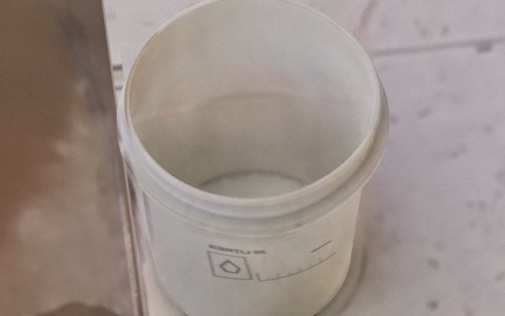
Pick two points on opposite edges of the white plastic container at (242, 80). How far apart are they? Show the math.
Physical span ≈ 31.2 cm
Opposite edges: (122, 158), (381, 158)
Span in the image = 381 - 122 = 259 px
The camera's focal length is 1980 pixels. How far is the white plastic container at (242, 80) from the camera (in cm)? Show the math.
Depth = focal length × physical span / span in the image = 1980 × 31.2 / 259 = 238.5 cm
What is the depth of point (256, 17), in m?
2.509
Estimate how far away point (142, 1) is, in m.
2.940
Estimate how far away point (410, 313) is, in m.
2.613
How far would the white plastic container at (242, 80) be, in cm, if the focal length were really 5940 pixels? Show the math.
Depth = focal length × physical span / span in the image = 5940 × 31.2 / 259 = 715.6 cm
